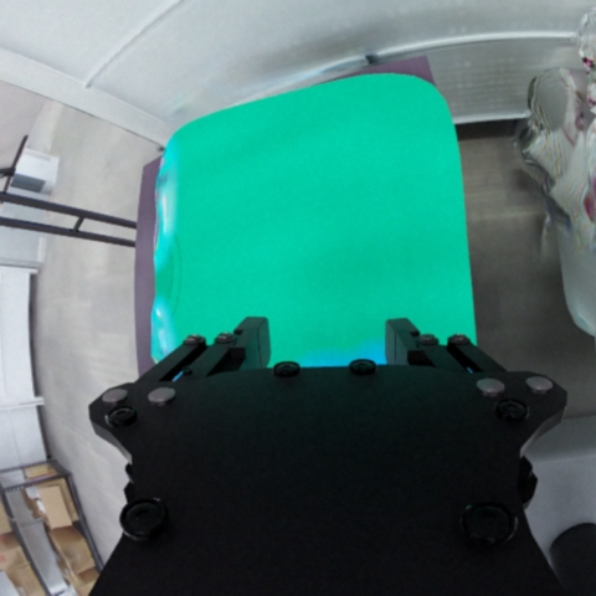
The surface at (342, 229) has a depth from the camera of 242 millimetres.
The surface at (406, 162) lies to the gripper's right.
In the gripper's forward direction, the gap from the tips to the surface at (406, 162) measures 128 millimetres.
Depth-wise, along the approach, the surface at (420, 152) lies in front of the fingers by 128 millimetres.
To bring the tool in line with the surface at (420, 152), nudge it right.
